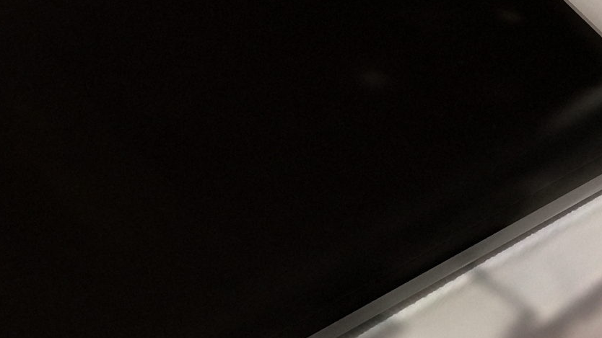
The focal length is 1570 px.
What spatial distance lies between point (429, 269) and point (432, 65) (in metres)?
0.038

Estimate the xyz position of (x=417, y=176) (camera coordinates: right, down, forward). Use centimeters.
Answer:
(1.9, 0.1, 26.4)

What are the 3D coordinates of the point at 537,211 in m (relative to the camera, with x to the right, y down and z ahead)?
(0.040, 0.007, 0.265)

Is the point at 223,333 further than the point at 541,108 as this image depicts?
No

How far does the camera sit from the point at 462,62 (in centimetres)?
27.6

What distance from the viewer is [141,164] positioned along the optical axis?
0.262m

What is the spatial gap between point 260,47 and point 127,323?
0.186 ft

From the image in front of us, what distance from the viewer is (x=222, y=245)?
0.837 ft

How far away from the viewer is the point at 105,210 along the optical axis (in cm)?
25.7

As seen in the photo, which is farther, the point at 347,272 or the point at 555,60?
the point at 555,60

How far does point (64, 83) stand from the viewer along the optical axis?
268mm

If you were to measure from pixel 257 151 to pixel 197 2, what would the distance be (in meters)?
0.032

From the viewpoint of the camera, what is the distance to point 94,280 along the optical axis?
0.251m

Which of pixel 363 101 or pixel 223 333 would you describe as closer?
pixel 223 333

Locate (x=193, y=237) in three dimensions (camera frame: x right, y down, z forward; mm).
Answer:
(-17, 11, 256)

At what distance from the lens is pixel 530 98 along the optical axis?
273 millimetres

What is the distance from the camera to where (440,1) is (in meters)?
0.282

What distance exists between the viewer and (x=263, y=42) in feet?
0.902

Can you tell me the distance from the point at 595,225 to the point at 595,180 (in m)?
0.010
